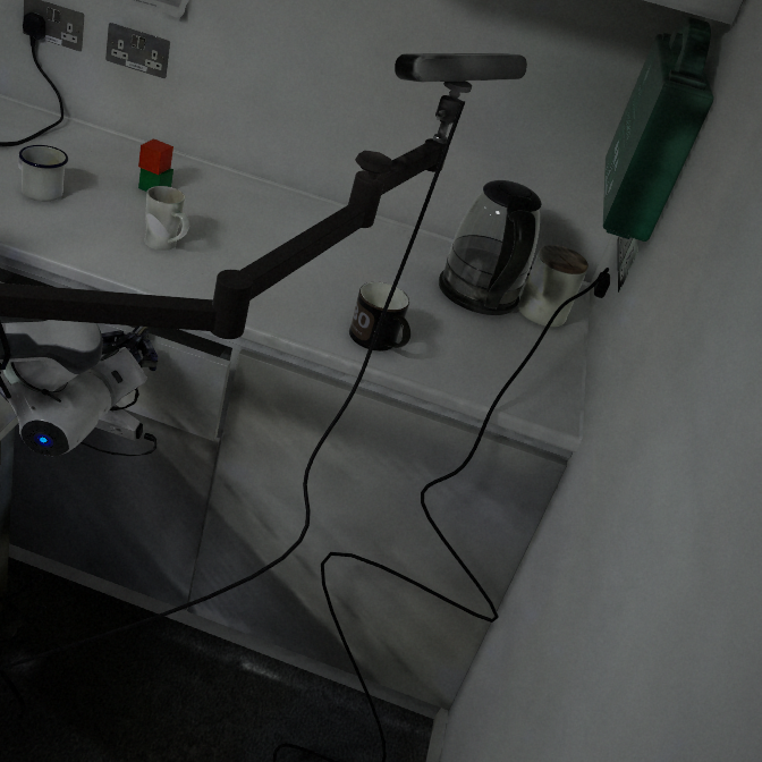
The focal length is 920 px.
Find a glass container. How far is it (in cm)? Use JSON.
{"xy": [484, 262], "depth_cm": 175.3}
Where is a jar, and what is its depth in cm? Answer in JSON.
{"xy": [543, 297], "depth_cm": 178.9}
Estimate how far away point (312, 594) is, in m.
1.893
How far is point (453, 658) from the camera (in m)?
1.876
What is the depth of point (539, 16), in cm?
177.0
